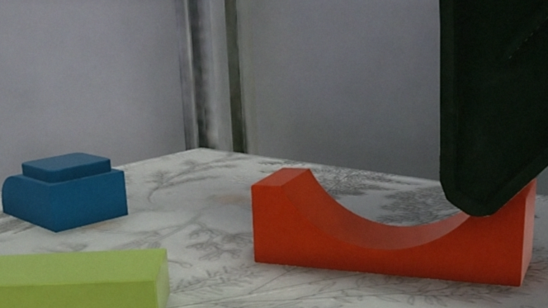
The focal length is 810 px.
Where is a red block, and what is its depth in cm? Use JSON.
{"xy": [450, 252], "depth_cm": 21.5}
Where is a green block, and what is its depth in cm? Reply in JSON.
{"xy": [3, 289], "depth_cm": 19.9}
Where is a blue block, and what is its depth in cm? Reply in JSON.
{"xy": [54, 191], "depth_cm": 28.8}
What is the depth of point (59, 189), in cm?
28.9
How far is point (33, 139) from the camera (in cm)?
39.4
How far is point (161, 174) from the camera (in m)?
0.38
